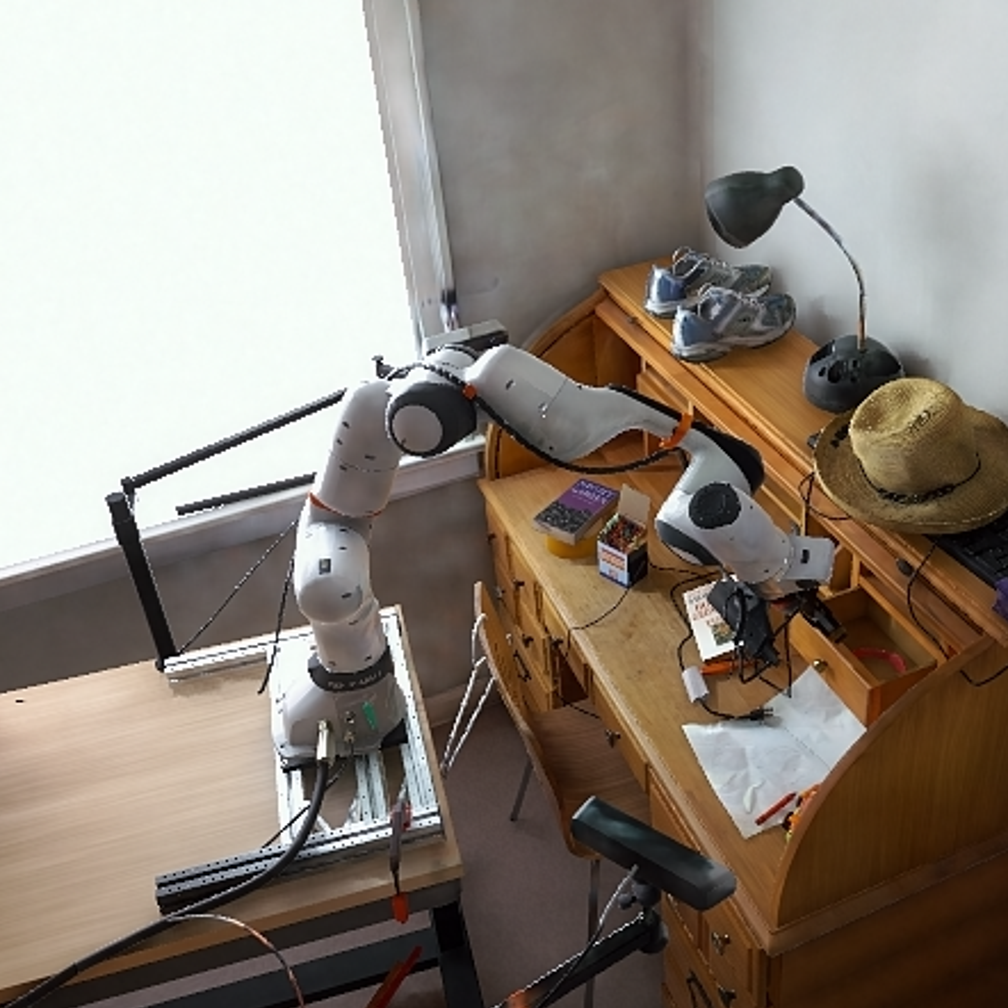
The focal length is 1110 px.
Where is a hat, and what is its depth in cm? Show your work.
Pixel: (949, 450)
Endpoints: (880, 527), (961, 399)
Size in the image = √((961 − 880)² + (527 − 399)²) = 151 px
Physical size ≈ 21.4 cm
Distance from the camera = focal length × physical size ÷ size in the image = 1110 × 21.4 ÷ 151 = 157.3 cm
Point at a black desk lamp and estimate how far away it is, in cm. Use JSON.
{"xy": [860, 359], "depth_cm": 182.2}
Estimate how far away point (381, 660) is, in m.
1.767
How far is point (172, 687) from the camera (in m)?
2.004
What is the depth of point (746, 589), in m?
1.542
